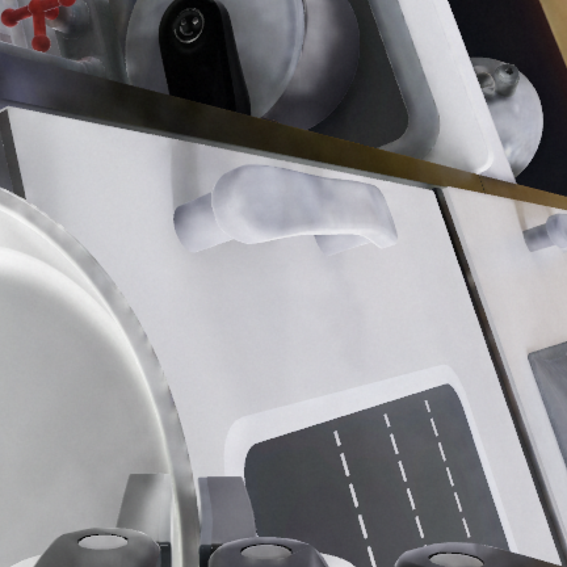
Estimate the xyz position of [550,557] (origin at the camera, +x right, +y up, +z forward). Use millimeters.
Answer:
(104, -106, 414)

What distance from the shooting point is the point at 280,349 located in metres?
0.271

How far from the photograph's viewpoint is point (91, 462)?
0.173 metres

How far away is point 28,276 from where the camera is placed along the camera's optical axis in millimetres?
179

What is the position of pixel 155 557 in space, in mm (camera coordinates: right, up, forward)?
(-13, -27, 103)

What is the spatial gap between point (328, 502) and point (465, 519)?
96 mm

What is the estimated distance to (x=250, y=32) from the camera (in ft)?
1.793

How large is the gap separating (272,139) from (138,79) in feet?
1.005

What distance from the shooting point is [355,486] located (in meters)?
0.285

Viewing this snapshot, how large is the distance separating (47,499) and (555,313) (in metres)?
0.427

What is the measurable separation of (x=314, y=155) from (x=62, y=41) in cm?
34.7

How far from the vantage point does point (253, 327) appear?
10.33 inches

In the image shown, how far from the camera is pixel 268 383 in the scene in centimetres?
26.0

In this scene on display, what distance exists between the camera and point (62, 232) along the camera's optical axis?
14.9 centimetres

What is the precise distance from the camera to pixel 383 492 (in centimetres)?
30.0

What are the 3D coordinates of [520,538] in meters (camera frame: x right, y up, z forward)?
(0.087, -0.093, 0.390)

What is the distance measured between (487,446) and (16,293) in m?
0.254
